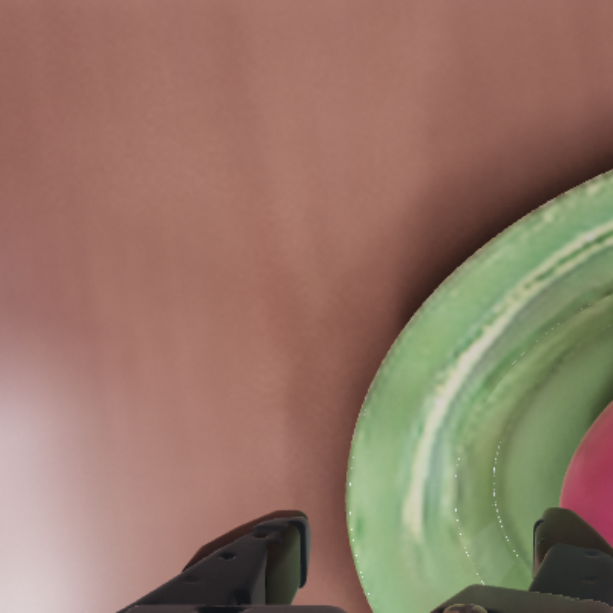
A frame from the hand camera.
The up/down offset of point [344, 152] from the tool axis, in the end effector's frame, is 2.6 inches up.
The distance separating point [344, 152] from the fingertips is 3.2 inches.
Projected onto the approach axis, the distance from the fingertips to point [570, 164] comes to 1.8 inches.
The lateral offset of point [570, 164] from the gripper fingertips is 1.5 inches to the right.
